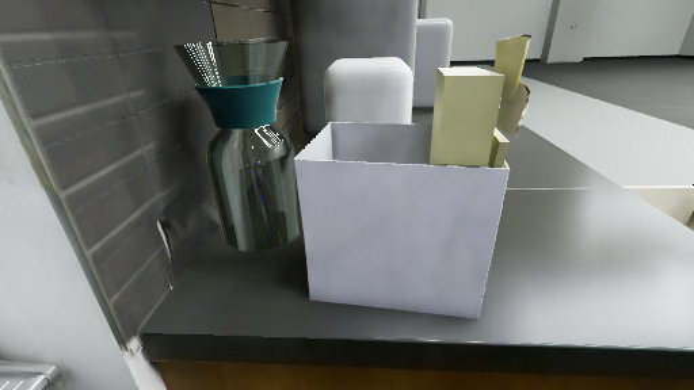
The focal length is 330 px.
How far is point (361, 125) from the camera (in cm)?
36.7
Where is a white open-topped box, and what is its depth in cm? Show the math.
Pixel: (353, 198)
Edge pixels: (299, 204), (498, 226)
Span in pixels = sqrt((498 - 299)^2 + (226 - 204)^2) = 200 px
Real span: about 16.2 cm
Depth = focal length * real span / span in pixels = 330 * 16.2 / 200 = 26.7 cm
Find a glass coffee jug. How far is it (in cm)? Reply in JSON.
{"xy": [232, 85], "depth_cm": 32.6}
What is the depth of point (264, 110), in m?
0.358
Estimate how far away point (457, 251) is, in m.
0.277
